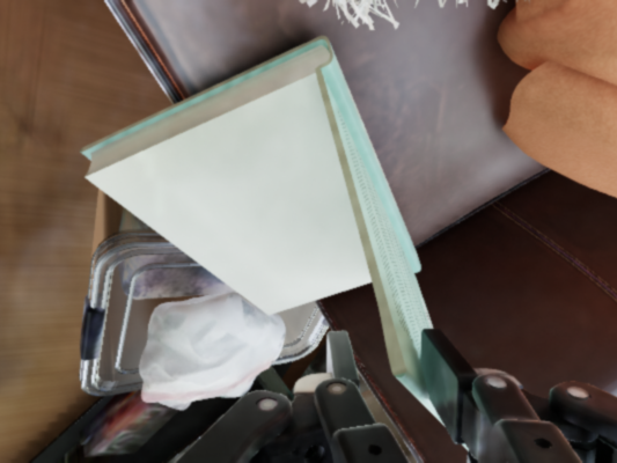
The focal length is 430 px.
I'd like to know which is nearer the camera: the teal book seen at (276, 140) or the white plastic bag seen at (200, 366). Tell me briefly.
The teal book, it seems.
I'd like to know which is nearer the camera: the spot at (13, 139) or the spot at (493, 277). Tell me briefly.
The spot at (493, 277), it seems.
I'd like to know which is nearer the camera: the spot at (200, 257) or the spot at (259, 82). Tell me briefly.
The spot at (259, 82), it seems.
